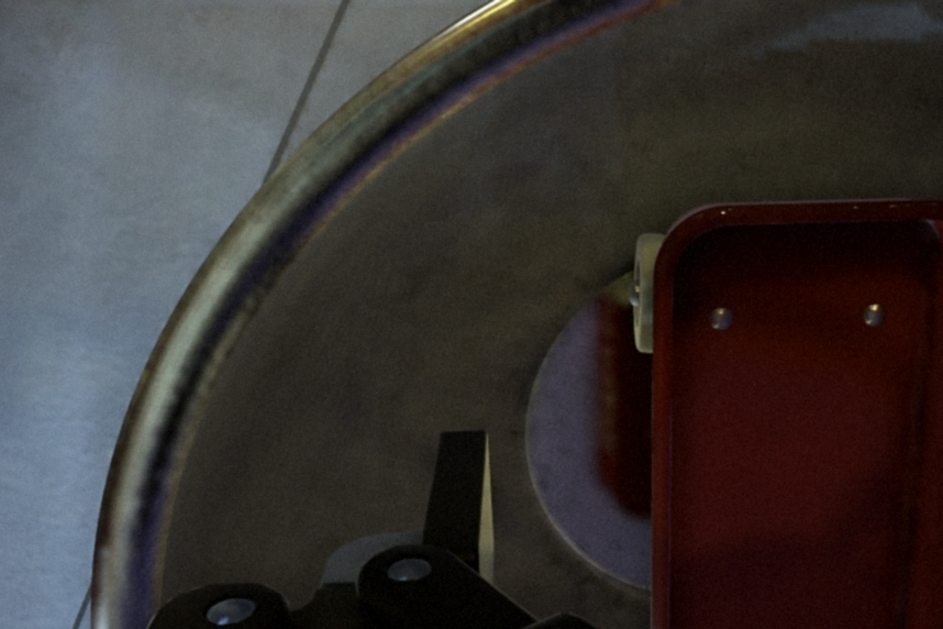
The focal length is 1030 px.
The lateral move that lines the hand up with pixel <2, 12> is 12cm left.
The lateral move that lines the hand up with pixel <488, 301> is 4cm left.
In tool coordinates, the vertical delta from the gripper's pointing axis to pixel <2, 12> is 7cm up.
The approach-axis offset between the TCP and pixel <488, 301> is 3cm.
